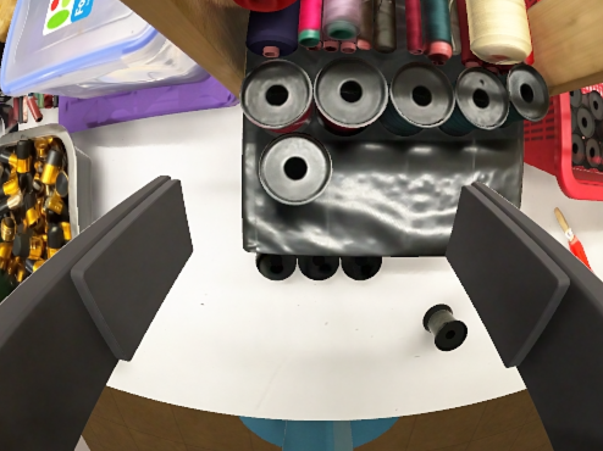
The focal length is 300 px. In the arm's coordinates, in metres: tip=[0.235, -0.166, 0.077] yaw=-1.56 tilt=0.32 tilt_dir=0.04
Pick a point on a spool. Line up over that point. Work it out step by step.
Spool: pixel (299, 166)
Spot straight below the gripper: (319, 194)
Offset right in the image ≈ -0.011 m
Offset up in the image ≈ 0.015 m
Image right, in the arm's axes = (cos(yaw), sin(yaw)) = (cos(-1.56), sin(-1.56)) = (0.011, -1.000)
Image up, in the arm's axes = (-sin(yaw), cos(yaw)) = (1.000, 0.011)
Move = offset right × image right + offset up × image up = -0.011 × (0.011, -1.000) + 0.015 × (1.000, 0.011) = (0.015, 0.011) m
Goal = tip + move = (0.235, -0.166) + (0.015, 0.011) = (0.250, -0.155) m
Length of the move = √(0.015² + 0.011²) = 0.019 m
Already lined up (within 0.02 m)? 0.019 < 0.02, so yes
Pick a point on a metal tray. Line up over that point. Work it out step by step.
Metal tray: pixel (79, 160)
Spot straight below the gripper: (319, 194)
Offset right in the image ≈ -0.215 m
Offset up in the image ≈ 0.025 m
Image right, in the arm's axes = (cos(yaw), sin(yaw)) = (cos(-1.56), sin(-1.56)) = (0.011, -1.000)
Image up, in the arm's axes = (-sin(yaw), cos(yaw)) = (1.000, 0.011)
Move = offset right × image right + offset up × image up = -0.215 × (0.011, -1.000) + 0.025 × (1.000, 0.011) = (0.023, 0.215) m
Goal = tip + move = (0.235, -0.166) + (0.023, 0.215) = (0.258, 0.049) m
Length of the move = √(0.023² + 0.215²) = 0.216 m
Already lined up (within 0.02 m)? 0.216 ≥ 0.02, so no
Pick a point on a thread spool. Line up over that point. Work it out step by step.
Thread spool: pixel (386, 26)
Spot straight below the gripper: (319, 194)
Offset right in the image ≈ 0.033 m
Offset up in the image ≈ 0.092 m
Image right, in the arm's axes = (cos(yaw), sin(yaw)) = (cos(-1.56), sin(-1.56)) = (0.011, -1.000)
Image up, in the arm's axes = (-sin(yaw), cos(yaw)) = (1.000, 0.011)
Move = offset right × image right + offset up × image up = 0.033 × (0.011, -1.000) + 0.092 × (1.000, 0.011) = (0.092, -0.032) m
Goal = tip + move = (0.235, -0.166) + (0.092, -0.032) = (0.327, -0.198) m
Length of the move = √(0.092² + (-0.032)²) = 0.097 m
Already lined up (within 0.02 m)? 0.097 ≥ 0.02, so no
